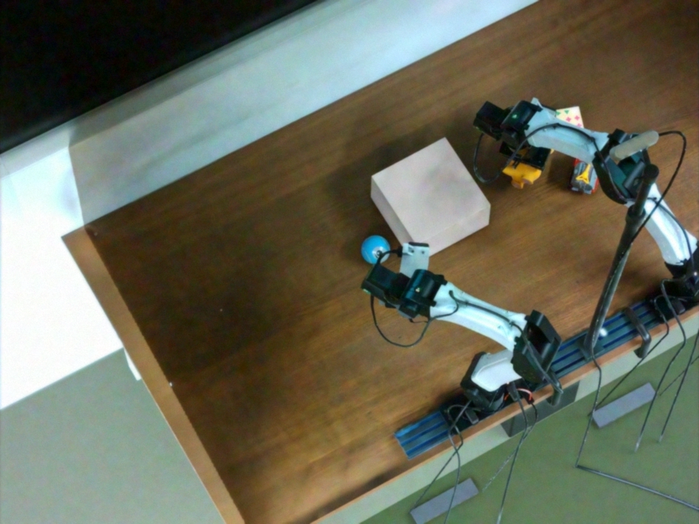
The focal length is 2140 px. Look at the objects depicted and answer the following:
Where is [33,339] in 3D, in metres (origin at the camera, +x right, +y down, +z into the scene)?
(-0.732, 0.179, 4.955)

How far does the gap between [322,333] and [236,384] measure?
0.693 feet

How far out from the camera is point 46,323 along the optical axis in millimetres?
4920

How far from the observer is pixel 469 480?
5100mm

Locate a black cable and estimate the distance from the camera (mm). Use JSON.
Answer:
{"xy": [680, 162], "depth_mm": 3731}

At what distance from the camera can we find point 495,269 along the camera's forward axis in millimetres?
4538

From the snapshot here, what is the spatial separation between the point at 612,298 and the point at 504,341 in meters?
0.58

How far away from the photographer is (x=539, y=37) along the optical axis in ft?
15.62

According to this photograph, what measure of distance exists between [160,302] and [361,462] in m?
0.55

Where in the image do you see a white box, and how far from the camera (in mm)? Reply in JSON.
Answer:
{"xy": [439, 218], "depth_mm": 4472}

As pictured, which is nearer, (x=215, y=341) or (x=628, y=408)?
(x=215, y=341)

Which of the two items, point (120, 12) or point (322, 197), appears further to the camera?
point (322, 197)

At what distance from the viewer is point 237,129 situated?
457.4 cm

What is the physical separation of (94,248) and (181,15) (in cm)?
66.7

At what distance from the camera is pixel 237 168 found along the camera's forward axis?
182.49 inches

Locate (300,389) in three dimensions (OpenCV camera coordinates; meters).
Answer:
(-0.102, 0.264, 4.434)

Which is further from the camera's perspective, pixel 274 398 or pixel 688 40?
pixel 688 40

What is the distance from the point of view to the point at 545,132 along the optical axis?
4282 millimetres

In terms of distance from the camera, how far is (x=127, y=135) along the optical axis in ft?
14.24
